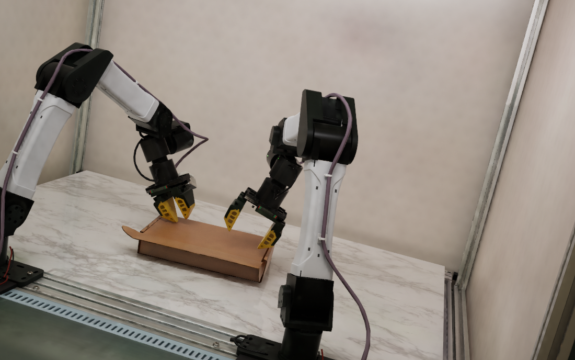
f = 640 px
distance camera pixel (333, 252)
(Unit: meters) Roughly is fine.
1.7
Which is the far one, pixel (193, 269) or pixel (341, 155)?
pixel (193, 269)
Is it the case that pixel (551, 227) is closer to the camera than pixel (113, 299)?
yes
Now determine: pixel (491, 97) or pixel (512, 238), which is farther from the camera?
pixel (491, 97)
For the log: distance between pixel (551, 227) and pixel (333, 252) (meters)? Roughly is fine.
0.8
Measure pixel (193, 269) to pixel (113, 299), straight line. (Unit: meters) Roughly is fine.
0.2
